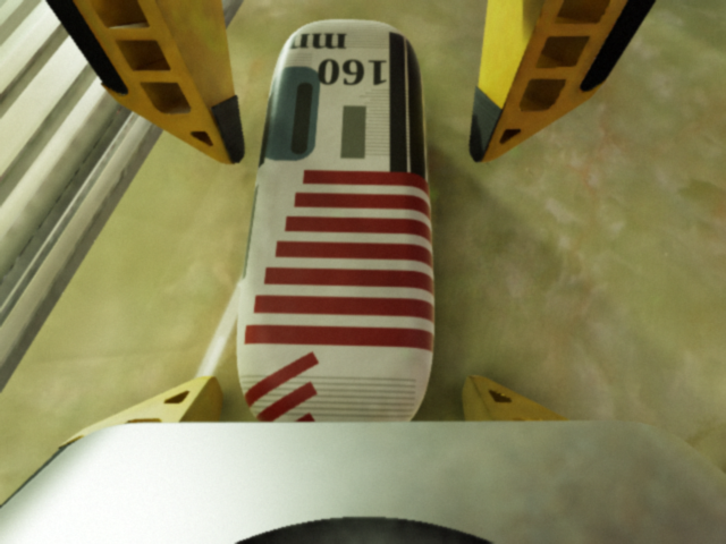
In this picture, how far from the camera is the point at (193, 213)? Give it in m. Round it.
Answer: Somewhere near 0.15 meters.
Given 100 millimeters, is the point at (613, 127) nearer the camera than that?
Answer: nope
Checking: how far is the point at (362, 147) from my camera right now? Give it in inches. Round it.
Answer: I'd estimate 5 inches.
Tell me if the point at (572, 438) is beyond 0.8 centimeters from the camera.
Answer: yep
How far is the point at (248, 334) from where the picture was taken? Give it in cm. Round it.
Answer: I'd estimate 10 centimeters.
